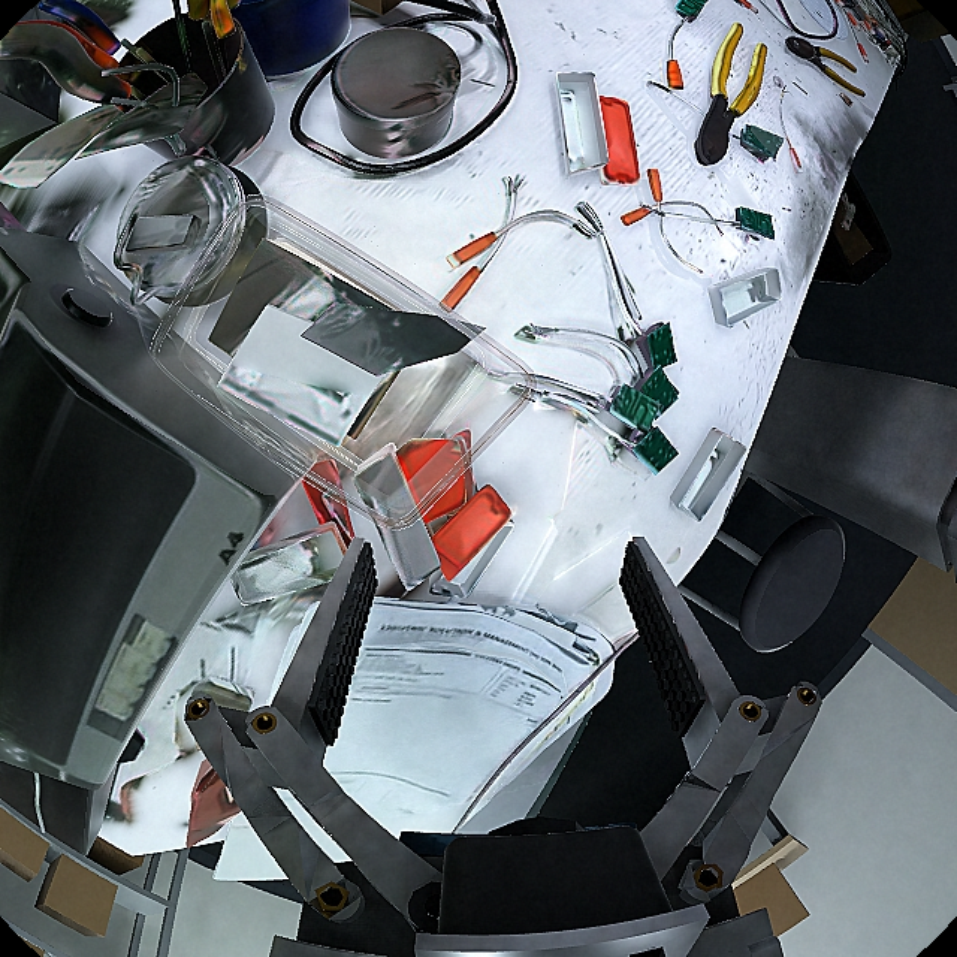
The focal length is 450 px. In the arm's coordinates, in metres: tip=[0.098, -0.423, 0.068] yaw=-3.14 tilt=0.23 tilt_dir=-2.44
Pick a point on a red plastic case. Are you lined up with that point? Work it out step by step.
Red plastic case: at (417, 447)
Where the gripper would land: (462, 469)
Error right in the picture ≈ -0.026 m
Error up in the picture ≈ 0.014 m
Picture right, in the arm's axes = (cos(yaw), sin(yaw)) = (cos(-3.14), sin(-3.14)) = (-1.000, -0.002)
Picture up, in the arm's axes = (-sin(yaw), cos(yaw)) = (0.002, -1.000)
Move = error right × picture right + error up × picture up = -0.026 × (-1.000, -0.002) + 0.014 × (0.002, -1.000) = (0.026, -0.014) m
New position = tip + move = (0.098, -0.423) + (0.026, -0.014) = (0.124, -0.437) m
Distance to move = √(0.026² + (-0.014)²) = 0.030 m
Lined up (within 0.02 m)? 0.030 ≥ 0.02, so no
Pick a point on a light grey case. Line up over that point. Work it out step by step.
Light grey case: at (739, 301)
Where the gripper would land: (462, 469)
Error right in the picture ≈ 0.219 m
Error up in the picture ≈ 0.122 m
Picture right, in the arm's axes = (cos(yaw), sin(yaw)) = (cos(-3.14), sin(-3.14)) = (-1.000, -0.002)
Picture up, in the arm's axes = (-sin(yaw), cos(yaw)) = (0.002, -1.000)
Move = error right × picture right + error up × picture up = 0.219 × (-1.000, -0.002) + 0.122 × (0.002, -1.000) = (-0.219, -0.122) m
New position = tip + move = (0.098, -0.423) + (-0.219, -0.122) = (-0.121, -0.545) m
Distance to move = √((-0.219)² + (-0.122)²) = 0.251 m
Lined up before the move (within 0.02 m)? 0.251 ≥ 0.02, so no
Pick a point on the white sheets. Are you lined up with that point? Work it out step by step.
White sheets: at (385, 624)
Where the gripper would land: (462, 469)
Error right in the picture ≈ -0.054 m
Error up in the picture ≈ -0.103 m
Picture right, in the arm's axes = (cos(yaw), sin(yaw)) = (cos(-3.14), sin(-3.14)) = (-1.000, -0.002)
Picture up, in the arm's axes = (-sin(yaw), cos(yaw)) = (0.002, -1.000)
Move = error right × picture right + error up × picture up = -0.054 × (-1.000, -0.002) + (-0.103) × (0.002, -1.000) = (0.054, 0.103) m
New position = tip + move = (0.098, -0.423) + (0.054, 0.103) = (0.152, -0.320) m
Distance to move = √(0.054² + 0.103²) = 0.116 m
Lined up (within 0.02 m)? 0.116 ≥ 0.02, so no
